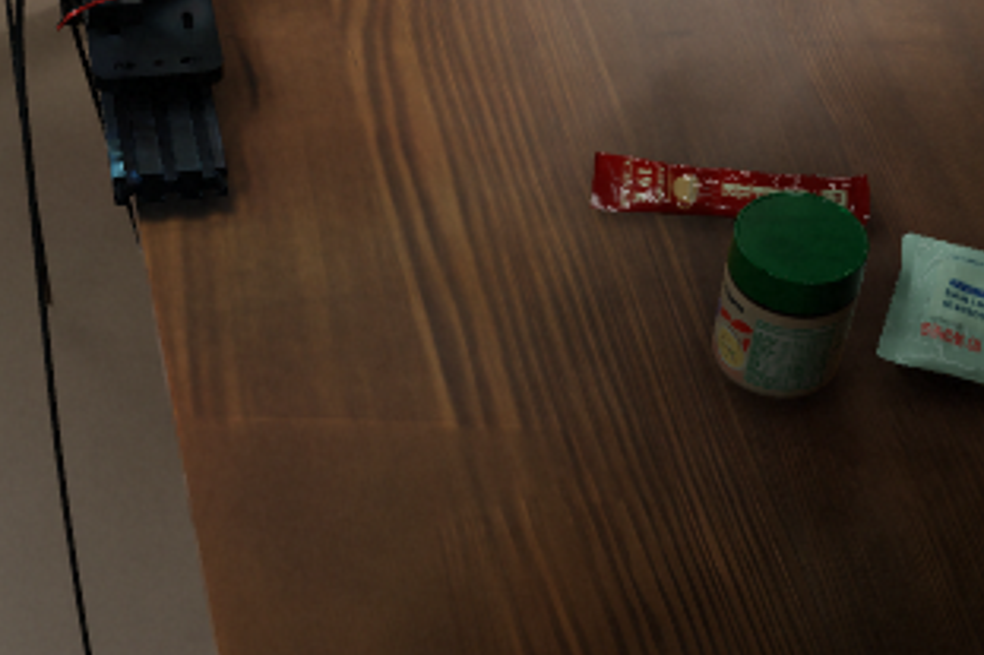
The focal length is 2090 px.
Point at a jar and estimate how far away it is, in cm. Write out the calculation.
Location: (786, 355)
Edges: (715, 324), (842, 351)
Size in pixels = √((842 − 715)² + (351 − 324)²) = 130 px
Actual size ≈ 6.4 cm
Distance from the camera = focal length × actual size ÷ size in pixels = 2090 × 6.4 ÷ 130 = 102.9 cm
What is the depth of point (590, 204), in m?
1.146
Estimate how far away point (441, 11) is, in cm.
125.5
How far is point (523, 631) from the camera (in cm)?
94.1
